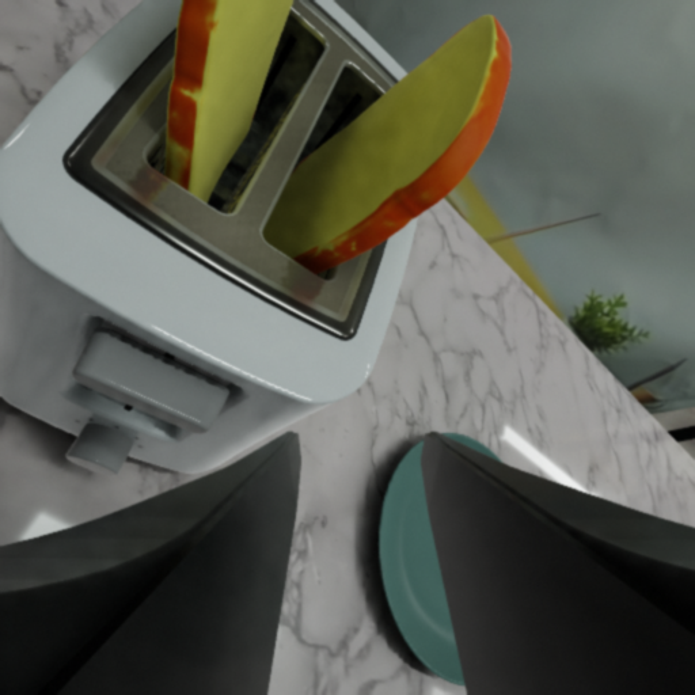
Please verify whether the lens is less than 5 cm from the surface at 694,570. Reply YES or NO.
Answer:
YES
Determine the additional camera distance of the surface at 430,170 over the surface at 686,657. In centimetres, please.
Answer:
10.6 cm
Roughly how far is the toast slice located at 437,133 from the surface at 22,435 in the actual scene, in centimetres?
Answer:
25.0 cm
In this picture, how far from the camera is the toast slice located at 437,133, in centimetres?
Answer:
14.1 cm
Say the depth of the surface at 22,435. In centimetres, please.
Answer:
23.6 cm
Distance of the surface at 101,4 from the lens, in centimetres?
Answer:
35.7 cm
Please determine how far apart the surface at 430,170 and the surface at 686,657 are. In centimetres, please.
Answer:
12.9 cm
Would you say the surface at 569,561 is behind the surface at 452,292, depth-wise, from the camera's view? Reply YES or NO.
Answer:
NO
